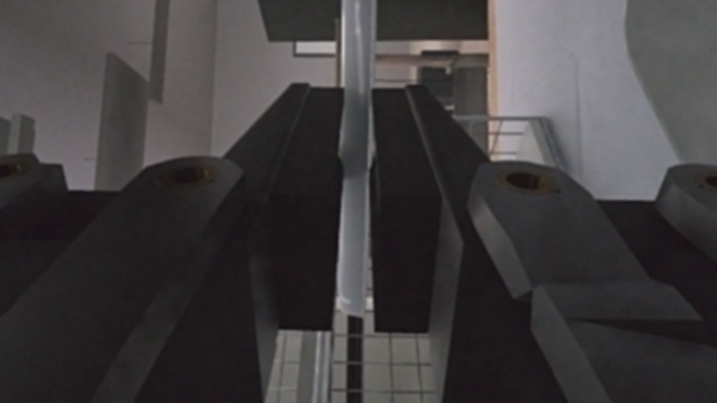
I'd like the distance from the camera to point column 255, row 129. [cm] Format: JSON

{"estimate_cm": 7.4}

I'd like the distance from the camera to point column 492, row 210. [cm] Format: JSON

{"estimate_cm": 4.1}

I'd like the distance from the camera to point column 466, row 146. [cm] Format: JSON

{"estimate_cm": 6.9}

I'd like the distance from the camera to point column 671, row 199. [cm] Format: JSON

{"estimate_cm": 4.8}

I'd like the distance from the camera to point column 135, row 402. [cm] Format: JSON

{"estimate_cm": 5.4}

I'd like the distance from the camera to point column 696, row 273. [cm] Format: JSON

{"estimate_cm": 4.6}

